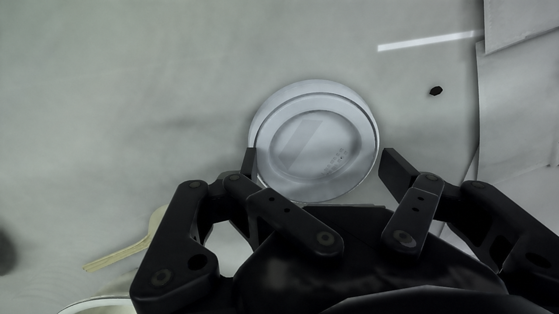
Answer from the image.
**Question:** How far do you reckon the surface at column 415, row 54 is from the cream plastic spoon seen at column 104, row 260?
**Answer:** 12.6 in

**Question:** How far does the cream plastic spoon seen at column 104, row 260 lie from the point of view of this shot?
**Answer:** 8.9 in

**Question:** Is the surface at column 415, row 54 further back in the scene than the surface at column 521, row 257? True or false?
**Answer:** True

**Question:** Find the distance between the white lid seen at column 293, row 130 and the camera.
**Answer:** 6.2 in

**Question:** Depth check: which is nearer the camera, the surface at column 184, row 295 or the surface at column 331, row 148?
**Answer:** The surface at column 184, row 295

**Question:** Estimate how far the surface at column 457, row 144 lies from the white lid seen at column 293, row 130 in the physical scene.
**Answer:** 5.2 in

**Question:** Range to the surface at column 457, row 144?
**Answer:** 7.1 in

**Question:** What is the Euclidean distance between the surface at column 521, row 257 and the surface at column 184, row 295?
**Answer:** 4.1 in

